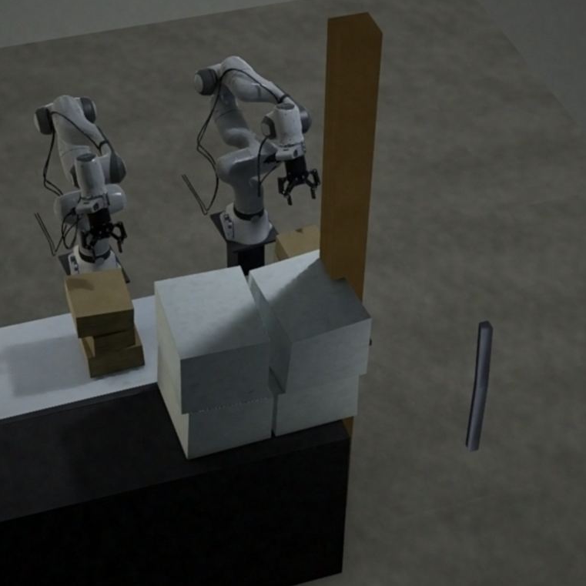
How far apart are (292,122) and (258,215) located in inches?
22.60

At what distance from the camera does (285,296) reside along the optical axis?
459.7 cm

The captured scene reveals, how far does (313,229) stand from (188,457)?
3.221 feet

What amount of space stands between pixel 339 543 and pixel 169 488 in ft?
2.616

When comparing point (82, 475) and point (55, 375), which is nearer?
point (82, 475)

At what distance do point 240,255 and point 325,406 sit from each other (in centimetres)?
99.2

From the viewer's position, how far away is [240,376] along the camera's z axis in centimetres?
446.7

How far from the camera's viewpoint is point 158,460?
15.235 feet

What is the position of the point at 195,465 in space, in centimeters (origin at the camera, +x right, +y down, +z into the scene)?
(-31.6, 55.8, 463.1)

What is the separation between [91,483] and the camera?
14.987ft

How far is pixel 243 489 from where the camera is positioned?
4.731 meters

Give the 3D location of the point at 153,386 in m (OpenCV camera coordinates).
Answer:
(-0.476, 0.318, 4.885)

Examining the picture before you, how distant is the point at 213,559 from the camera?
4928 millimetres

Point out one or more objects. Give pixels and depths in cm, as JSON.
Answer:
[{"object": "white box", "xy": [293, 319], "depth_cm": 452.3}, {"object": "brown carton", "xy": [107, 290], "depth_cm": 483.7}]

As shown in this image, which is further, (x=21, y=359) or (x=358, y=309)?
(x=21, y=359)

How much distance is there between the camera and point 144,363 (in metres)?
4.943

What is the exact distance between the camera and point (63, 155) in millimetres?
5072
